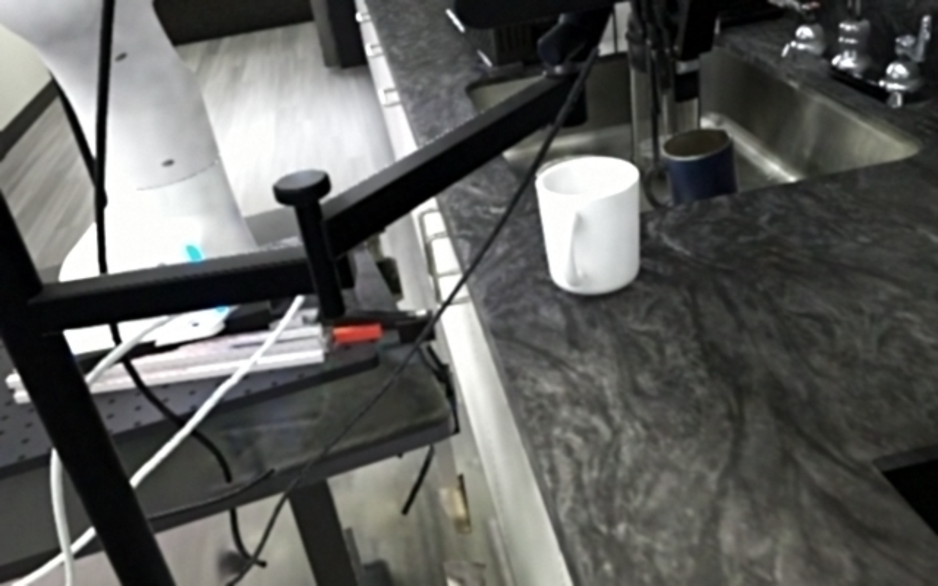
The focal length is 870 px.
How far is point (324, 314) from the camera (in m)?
0.413
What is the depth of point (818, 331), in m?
0.621
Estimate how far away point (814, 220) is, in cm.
76.5
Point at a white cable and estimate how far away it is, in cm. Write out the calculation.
Pixel: (295, 306)
Edges: (155, 465), (303, 301)
Apparent span = √((303 - 155)² + (465 - 301)²) = 221 px
Physical span ≈ 16.2 cm
Distance from the camera = focal length × physical span / apparent span = 870 × 16.2 / 221 = 63.8 cm
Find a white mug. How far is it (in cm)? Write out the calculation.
Pixel: (588, 242)
Edges: (587, 158), (587, 294)
Apparent span = 294 - 158 = 136 px
Physical span ≈ 11.6 cm
Distance from the camera = focal length × physical span / apparent span = 870 × 11.6 / 136 = 74.2 cm
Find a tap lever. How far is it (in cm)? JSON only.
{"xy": [915, 47], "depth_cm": 90.5}
